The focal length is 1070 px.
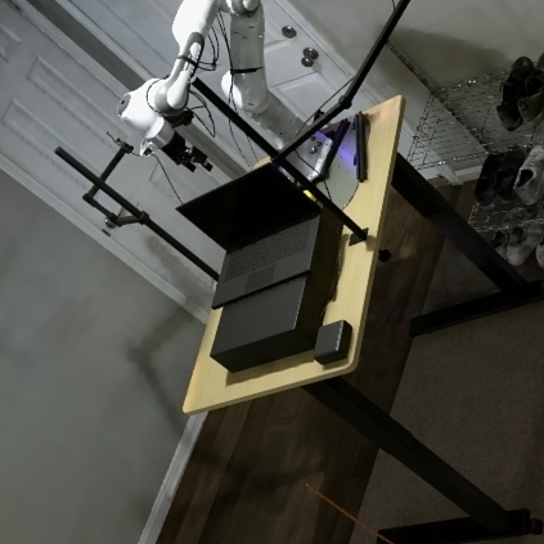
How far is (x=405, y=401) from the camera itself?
430.4cm

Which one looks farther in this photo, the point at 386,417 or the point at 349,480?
the point at 349,480

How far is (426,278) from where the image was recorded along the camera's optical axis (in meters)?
4.650

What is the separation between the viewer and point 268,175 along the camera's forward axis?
123.82 inches

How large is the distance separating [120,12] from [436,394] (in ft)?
6.924

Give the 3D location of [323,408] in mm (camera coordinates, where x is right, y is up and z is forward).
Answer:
(219, -582, 4626)

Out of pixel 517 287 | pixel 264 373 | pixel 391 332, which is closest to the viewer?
pixel 264 373

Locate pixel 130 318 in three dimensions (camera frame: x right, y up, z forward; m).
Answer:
(-0.651, -0.213, 4.929)

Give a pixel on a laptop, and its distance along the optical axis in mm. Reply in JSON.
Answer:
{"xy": [252, 233], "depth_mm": 3376}

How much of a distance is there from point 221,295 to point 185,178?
2007 mm

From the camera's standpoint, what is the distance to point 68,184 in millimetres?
4778

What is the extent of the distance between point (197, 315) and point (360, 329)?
2280 mm

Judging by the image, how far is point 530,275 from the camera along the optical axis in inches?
166.61

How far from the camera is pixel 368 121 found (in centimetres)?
355.8

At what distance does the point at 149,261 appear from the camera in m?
5.046

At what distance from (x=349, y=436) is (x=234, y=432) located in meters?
0.715

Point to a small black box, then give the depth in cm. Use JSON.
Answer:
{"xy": [333, 346], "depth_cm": 294.1}

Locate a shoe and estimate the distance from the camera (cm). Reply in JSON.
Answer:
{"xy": [540, 90], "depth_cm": 381.3}

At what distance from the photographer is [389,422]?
10.530 feet

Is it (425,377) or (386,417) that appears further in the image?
(425,377)
